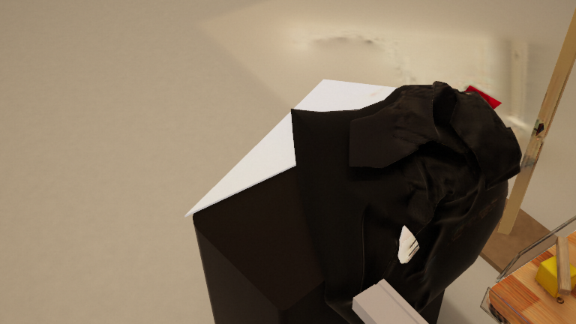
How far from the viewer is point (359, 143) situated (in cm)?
77.7

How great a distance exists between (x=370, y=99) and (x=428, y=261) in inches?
11.55

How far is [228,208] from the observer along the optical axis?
78.0 cm

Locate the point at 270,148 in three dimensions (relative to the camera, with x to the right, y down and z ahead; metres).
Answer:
(-0.027, -0.020, 0.863)

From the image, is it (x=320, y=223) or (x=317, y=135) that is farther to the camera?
(x=317, y=135)

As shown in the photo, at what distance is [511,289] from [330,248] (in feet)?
0.691

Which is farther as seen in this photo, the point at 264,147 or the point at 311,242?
the point at 264,147

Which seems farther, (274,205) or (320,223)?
(274,205)

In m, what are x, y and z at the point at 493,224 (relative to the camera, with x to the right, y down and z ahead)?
(0.358, 0.109, 0.986)

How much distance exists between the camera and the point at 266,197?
79.4cm

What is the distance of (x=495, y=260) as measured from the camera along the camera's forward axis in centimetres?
127.6

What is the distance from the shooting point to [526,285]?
24.12 inches

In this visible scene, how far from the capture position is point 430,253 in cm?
78.4

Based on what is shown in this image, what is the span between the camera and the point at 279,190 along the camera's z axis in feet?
2.637

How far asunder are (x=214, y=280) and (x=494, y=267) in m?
0.745

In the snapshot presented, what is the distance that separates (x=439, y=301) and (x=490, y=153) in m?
0.447

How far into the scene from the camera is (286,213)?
30.34 inches
